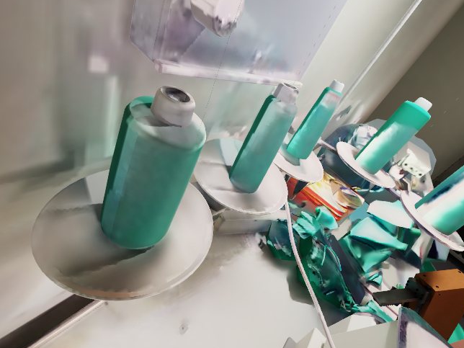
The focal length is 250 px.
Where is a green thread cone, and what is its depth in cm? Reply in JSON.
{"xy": [131, 222], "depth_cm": 15.8}
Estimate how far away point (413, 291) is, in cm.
43.9
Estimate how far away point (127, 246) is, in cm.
17.8
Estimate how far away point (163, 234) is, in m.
0.19
